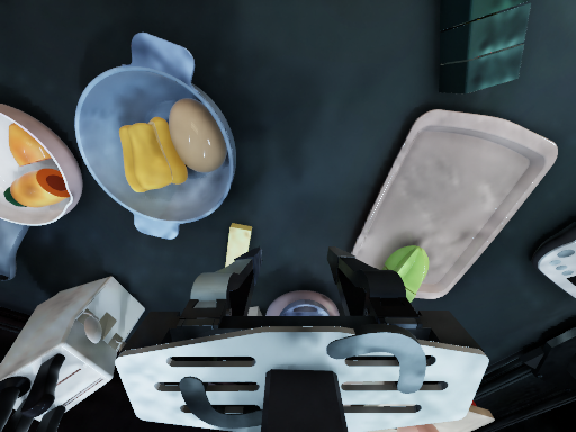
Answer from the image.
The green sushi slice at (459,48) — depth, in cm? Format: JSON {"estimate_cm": 16.6}
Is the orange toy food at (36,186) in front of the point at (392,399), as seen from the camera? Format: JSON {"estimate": false}
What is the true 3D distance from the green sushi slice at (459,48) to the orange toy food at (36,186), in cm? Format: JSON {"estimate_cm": 36.7}
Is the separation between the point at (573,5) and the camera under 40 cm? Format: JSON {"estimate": true}
